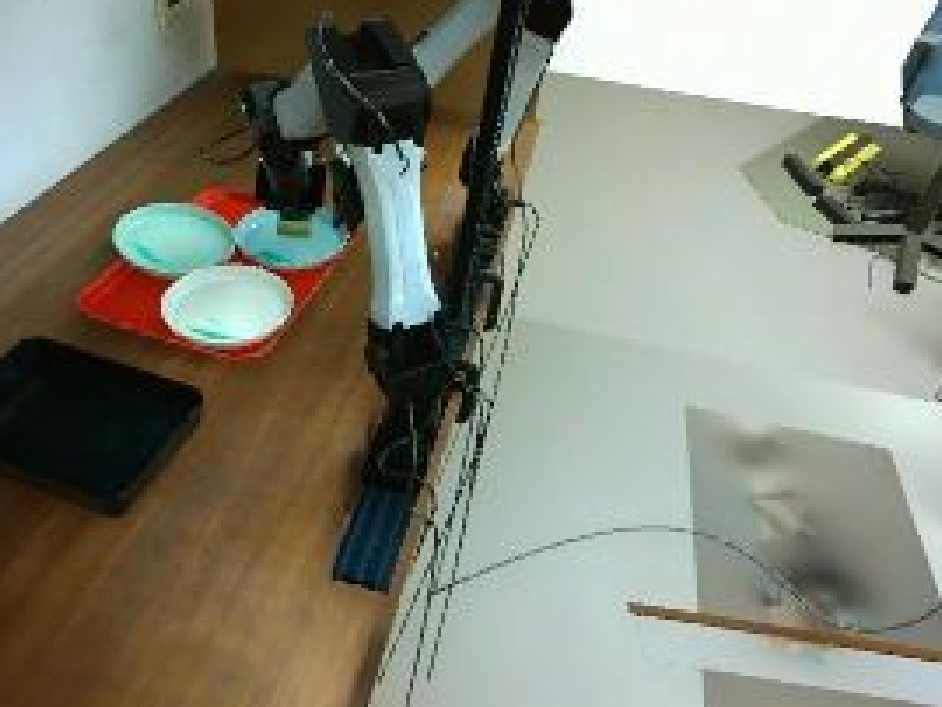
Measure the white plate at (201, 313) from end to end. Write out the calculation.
Real size ~ 18.3 cm
Edges: (161, 308), (289, 308)
Apparent size = 289 - 161 = 128 px
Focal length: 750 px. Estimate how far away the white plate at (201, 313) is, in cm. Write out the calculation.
Depth = focal length * real size / apparent size = 750 * 18.3 / 128 = 107.2 cm
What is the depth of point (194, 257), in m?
1.19
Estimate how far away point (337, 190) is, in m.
1.23
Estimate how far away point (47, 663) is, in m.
0.69
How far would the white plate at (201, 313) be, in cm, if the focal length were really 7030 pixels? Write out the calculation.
Depth = focal length * real size / apparent size = 7030 * 18.3 / 128 = 1005.1 cm
